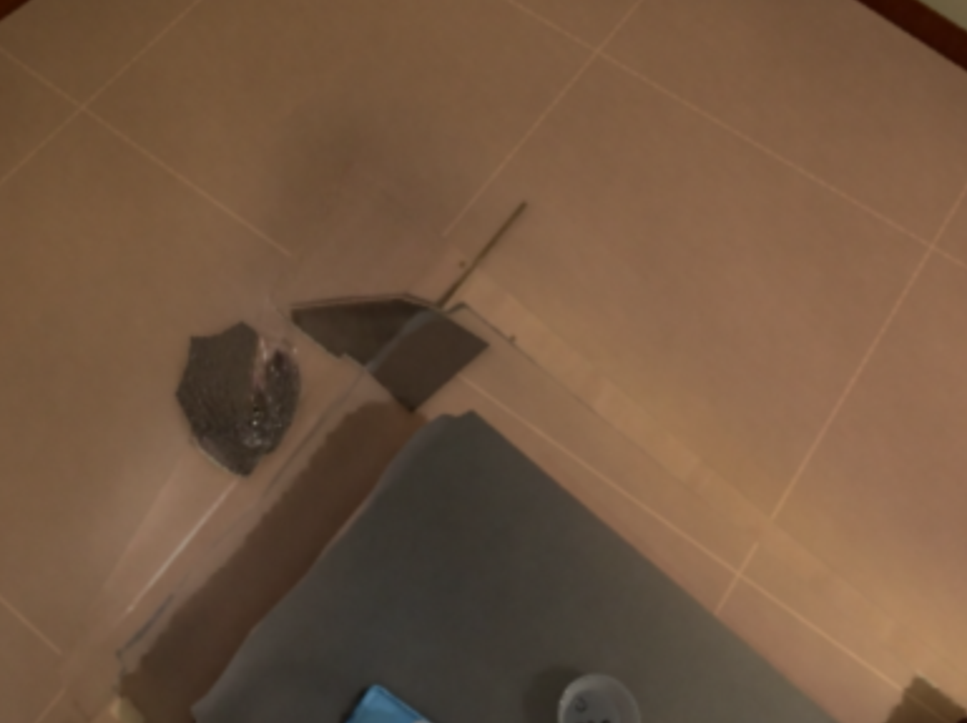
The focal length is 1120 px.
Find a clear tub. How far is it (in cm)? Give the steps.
Pixel: (599, 689)
Edge pixels: (558, 706), (637, 706)
Span in the image = 637 - 558 = 79 px
Real span ≈ 11.7 cm
Distance from the camera = focal length * real span / span in the image = 1120 * 11.7 / 79 = 165.9 cm
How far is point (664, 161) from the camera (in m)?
2.328
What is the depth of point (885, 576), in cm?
192.7
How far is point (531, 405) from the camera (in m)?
2.069
